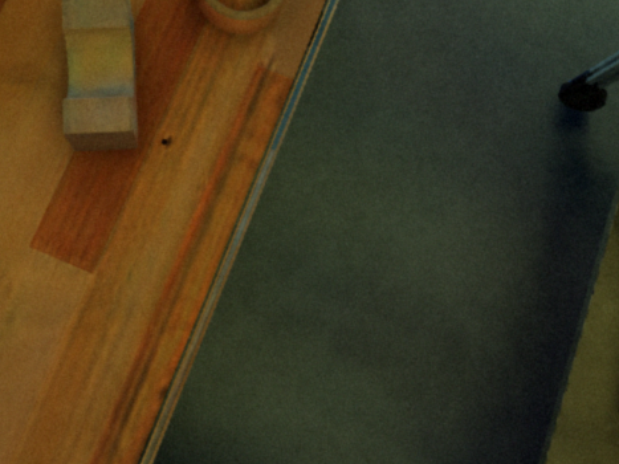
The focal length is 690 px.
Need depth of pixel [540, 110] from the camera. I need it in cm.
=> about 93.5 cm
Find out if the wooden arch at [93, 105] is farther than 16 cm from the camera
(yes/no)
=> yes
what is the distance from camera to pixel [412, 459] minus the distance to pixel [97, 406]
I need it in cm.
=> about 56.6 cm
